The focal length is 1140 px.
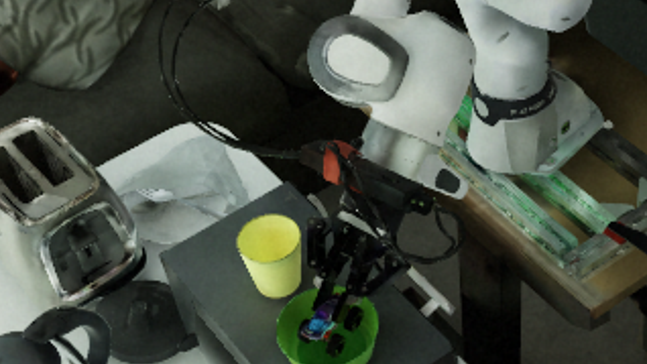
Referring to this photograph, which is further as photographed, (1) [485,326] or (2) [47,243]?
(1) [485,326]

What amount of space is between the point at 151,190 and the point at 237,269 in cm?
43.2

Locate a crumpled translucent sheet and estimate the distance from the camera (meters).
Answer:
(180, 171), 1.832 meters

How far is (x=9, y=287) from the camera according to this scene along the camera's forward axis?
1.740m

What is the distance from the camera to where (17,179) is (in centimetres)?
174.2

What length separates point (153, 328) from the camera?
5.339 ft

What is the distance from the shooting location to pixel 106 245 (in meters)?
1.660

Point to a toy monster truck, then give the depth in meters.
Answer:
[320, 318], 1.296 meters

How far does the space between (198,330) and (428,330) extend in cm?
31.1

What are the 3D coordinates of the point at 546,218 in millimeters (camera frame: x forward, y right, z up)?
(1723, 338, -56)

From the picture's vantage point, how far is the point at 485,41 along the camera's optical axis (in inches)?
64.33

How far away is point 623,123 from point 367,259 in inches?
30.84

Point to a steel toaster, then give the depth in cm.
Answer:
(27, 222), 157.1 cm

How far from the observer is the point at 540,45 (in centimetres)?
163.9

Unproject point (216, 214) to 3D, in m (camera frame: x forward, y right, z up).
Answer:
(1.767, -0.164, -0.051)

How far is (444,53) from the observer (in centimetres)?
123.7

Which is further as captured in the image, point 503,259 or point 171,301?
point 503,259

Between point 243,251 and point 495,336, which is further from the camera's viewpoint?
point 495,336

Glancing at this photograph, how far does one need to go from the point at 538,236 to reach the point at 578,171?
0.178m

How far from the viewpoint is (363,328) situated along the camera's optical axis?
135.4 cm
